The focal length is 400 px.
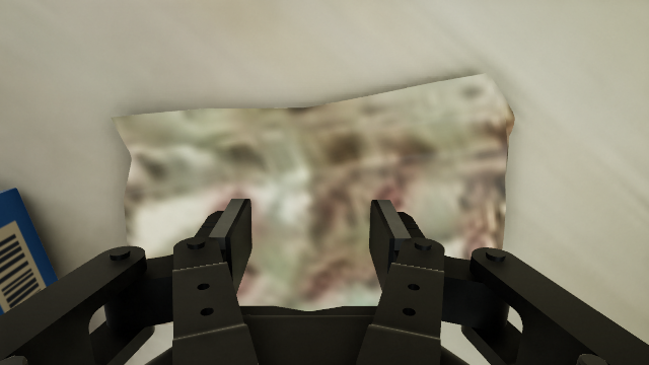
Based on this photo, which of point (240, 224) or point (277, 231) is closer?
point (240, 224)

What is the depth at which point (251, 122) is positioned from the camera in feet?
0.50

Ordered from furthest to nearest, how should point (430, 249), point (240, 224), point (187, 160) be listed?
point (187, 160) → point (240, 224) → point (430, 249)

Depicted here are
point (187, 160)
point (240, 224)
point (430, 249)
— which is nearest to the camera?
point (430, 249)

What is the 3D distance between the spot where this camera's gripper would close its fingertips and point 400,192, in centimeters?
3.7

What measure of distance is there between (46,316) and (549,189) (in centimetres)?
17.8

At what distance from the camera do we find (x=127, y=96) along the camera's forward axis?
6.18 inches

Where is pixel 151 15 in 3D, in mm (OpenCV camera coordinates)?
(-64, -61, 149)

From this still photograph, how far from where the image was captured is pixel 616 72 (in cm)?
15.8

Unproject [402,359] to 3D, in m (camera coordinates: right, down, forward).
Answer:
(0.012, 0.027, 0.061)

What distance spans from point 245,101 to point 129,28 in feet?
0.16

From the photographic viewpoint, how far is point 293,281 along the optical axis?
0.16 metres

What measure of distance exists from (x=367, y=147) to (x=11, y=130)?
0.461 ft

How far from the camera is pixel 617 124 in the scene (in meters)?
0.16

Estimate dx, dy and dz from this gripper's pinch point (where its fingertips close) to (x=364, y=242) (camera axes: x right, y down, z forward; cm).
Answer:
(2.1, 0.7, 0.6)

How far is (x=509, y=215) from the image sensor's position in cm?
17.4

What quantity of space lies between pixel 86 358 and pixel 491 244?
5.66 inches

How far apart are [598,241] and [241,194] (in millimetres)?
157

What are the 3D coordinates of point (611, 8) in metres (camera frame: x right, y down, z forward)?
(0.108, -0.065, 0.151)

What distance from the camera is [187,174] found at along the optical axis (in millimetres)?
154

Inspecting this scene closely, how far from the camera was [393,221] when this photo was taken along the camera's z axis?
133 mm

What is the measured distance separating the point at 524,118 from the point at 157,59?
14.6 centimetres

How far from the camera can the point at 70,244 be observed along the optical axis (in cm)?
17.4

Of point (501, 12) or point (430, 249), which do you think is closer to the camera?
point (430, 249)

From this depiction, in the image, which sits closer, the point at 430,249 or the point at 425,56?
the point at 430,249

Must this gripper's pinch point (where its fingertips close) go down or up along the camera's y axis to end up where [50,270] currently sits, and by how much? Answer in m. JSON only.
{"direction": "down", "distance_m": 0.021}

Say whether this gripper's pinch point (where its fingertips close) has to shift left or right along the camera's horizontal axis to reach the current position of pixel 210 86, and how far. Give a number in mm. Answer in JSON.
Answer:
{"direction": "left", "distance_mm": 39}
